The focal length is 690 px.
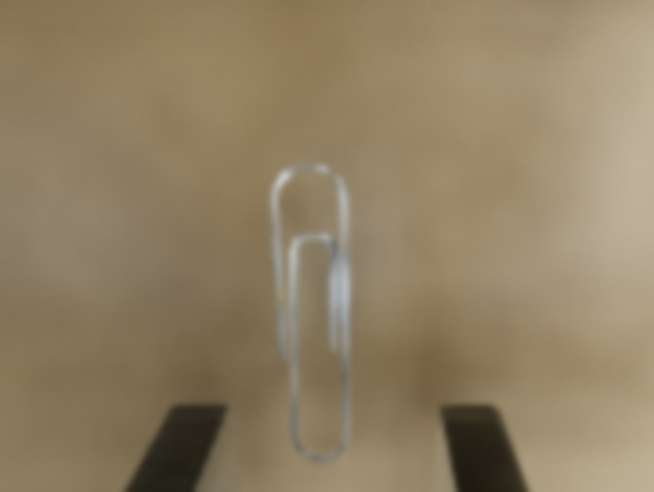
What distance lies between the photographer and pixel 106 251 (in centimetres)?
9.6

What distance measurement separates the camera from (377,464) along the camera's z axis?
109 mm

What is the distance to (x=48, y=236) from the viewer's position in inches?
3.78

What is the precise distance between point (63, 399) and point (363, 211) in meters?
0.05

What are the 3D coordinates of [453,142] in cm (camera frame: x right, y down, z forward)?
(1.7, -1.4, 8.8)

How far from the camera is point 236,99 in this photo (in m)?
0.09

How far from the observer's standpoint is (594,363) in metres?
0.10

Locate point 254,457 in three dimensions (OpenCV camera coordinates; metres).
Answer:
(-0.011, 0.033, 0.109)

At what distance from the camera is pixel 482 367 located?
3.96 inches

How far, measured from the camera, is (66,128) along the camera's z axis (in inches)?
3.54

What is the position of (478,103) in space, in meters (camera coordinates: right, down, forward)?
(0.020, -0.018, 0.085)

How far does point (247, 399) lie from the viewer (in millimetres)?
105

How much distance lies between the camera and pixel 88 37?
85 mm
